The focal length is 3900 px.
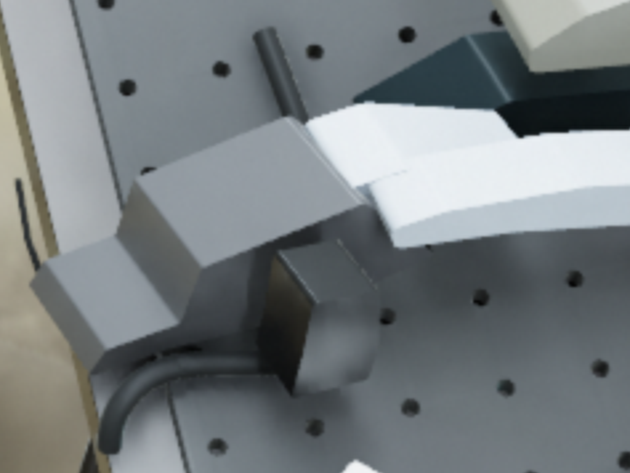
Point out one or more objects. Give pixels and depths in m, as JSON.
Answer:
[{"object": "thick cord", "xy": [139, 389], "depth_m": 1.161}]

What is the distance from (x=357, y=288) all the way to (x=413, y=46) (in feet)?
0.533

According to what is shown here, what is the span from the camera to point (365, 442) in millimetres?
1175

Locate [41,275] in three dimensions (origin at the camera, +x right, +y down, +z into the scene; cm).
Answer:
(-8.3, 1.2, 118.7)

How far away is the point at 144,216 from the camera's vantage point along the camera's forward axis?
1144 millimetres

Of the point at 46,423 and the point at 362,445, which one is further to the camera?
the point at 46,423

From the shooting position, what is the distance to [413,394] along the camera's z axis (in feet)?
3.877

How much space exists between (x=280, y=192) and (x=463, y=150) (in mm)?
54

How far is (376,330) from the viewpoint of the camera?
1.113m

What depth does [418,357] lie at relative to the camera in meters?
1.186

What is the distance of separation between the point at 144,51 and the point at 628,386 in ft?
0.600

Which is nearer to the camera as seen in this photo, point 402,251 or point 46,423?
point 402,251

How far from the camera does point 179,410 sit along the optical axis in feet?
3.847

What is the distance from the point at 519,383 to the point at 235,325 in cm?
9.0

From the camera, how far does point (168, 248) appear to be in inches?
44.73

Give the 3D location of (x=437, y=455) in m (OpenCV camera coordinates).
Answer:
(0.037, 0.066, 1.175)

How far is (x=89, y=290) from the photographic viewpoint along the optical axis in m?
1.172
